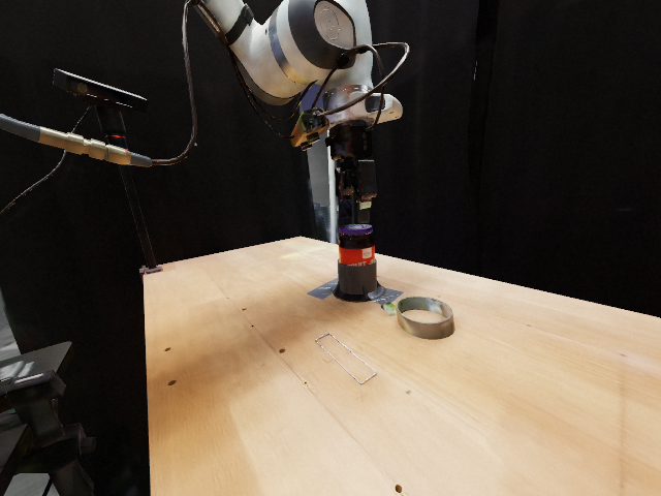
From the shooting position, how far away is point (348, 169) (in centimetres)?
42.0

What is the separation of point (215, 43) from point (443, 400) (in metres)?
1.160

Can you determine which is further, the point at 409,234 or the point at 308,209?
the point at 308,209

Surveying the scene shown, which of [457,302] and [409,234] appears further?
[409,234]

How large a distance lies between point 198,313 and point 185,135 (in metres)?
0.666

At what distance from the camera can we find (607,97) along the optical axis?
0.498 meters

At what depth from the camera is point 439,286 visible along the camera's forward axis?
48.9 cm

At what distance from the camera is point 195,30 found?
777 mm

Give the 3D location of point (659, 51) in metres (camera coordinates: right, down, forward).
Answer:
(0.608, -0.364, 0.437)

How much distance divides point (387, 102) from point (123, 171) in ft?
2.345

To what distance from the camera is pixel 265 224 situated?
1.043m

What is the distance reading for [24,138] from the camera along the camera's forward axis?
57.7 centimetres

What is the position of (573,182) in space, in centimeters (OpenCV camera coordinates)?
(58.2, -15.7, 56.5)

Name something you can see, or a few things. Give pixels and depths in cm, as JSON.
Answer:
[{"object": "cylindrical food container", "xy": [349, 252], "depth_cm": 44.5}]

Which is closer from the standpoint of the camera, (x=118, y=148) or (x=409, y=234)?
(x=118, y=148)

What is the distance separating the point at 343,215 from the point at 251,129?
69.4 cm

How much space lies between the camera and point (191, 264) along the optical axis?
775mm

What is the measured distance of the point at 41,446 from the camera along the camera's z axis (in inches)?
10.77
